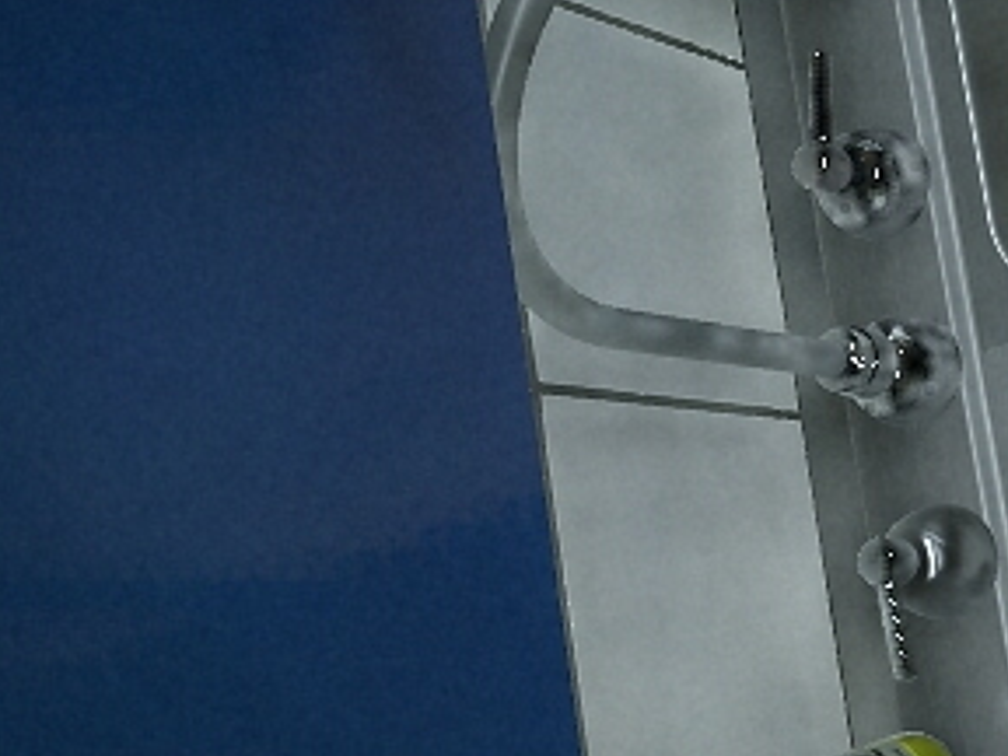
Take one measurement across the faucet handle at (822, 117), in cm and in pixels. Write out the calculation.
True span ~ 7.0 cm
Edge pixels: (822, 52), (822, 191)
Apparent span = 191 - 52 = 139 px
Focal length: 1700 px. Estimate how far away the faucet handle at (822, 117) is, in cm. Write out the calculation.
Distance = focal length * true span / apparent span = 1700 * 7.0 / 139 = 85.6 cm
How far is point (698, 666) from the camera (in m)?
0.830
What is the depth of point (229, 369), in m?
0.209
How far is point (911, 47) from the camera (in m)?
0.888
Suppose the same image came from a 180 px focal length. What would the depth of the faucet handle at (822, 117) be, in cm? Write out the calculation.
Distance = focal length * true span / apparent span = 180 * 7.0 / 139 = 9.1 cm
